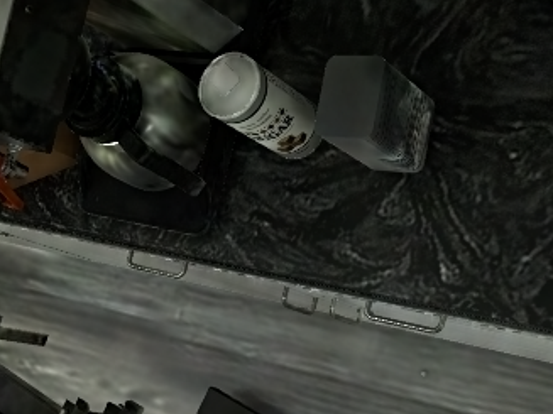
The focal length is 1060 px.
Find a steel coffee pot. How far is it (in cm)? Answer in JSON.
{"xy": [142, 146], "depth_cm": 125.2}
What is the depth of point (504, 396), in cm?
200.0
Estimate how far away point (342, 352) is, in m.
2.196
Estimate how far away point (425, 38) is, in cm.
126.4
